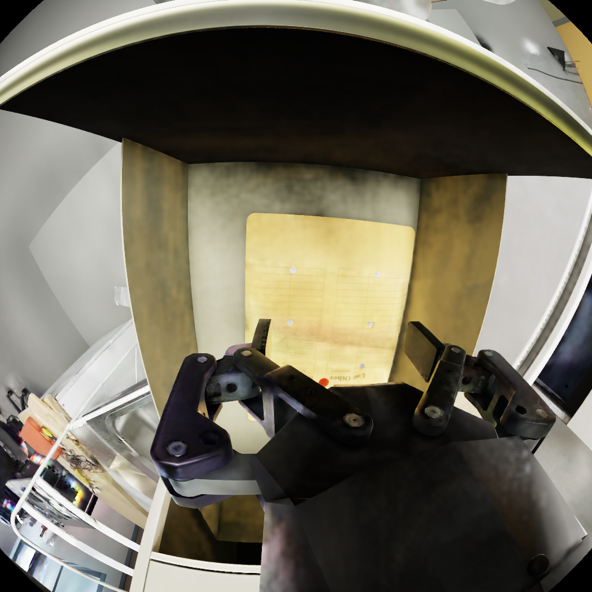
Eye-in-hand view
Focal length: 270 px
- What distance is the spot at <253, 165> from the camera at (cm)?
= 31.7
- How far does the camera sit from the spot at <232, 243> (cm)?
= 35.0
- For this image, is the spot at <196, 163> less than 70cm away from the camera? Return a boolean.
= True
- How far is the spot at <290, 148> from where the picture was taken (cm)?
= 23.3
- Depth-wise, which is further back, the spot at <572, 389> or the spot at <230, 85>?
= spot at <572, 389>
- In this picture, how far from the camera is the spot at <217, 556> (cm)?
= 37.3
